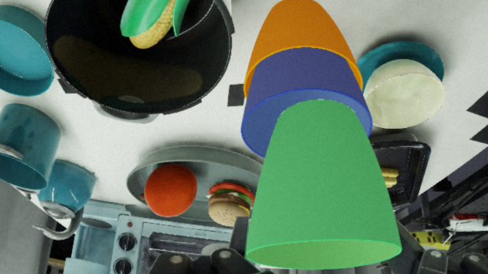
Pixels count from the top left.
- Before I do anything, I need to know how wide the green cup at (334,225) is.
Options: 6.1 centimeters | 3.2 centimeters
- 6.1 centimeters
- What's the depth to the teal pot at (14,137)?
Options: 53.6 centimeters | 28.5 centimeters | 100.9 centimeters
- 28.5 centimeters
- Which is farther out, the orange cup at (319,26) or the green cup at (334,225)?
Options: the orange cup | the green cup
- the orange cup
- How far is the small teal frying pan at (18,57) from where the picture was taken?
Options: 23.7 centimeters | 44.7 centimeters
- 23.7 centimeters
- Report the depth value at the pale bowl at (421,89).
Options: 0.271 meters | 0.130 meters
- 0.271 meters
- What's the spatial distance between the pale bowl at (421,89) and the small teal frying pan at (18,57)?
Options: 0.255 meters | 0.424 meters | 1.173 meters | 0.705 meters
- 0.424 meters
